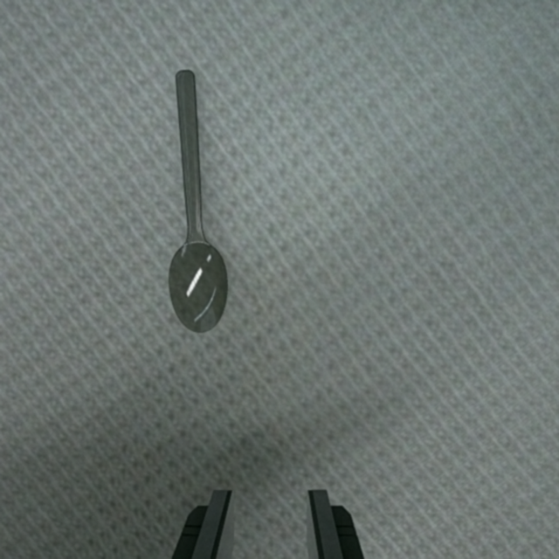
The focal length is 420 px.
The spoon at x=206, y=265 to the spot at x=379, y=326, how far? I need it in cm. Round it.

10

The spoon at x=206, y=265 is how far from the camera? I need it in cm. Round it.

22

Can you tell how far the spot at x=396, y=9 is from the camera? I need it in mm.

211

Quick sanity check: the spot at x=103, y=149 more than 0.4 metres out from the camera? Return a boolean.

false

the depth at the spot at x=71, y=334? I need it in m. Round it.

0.22

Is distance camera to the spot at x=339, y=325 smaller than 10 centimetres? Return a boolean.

false

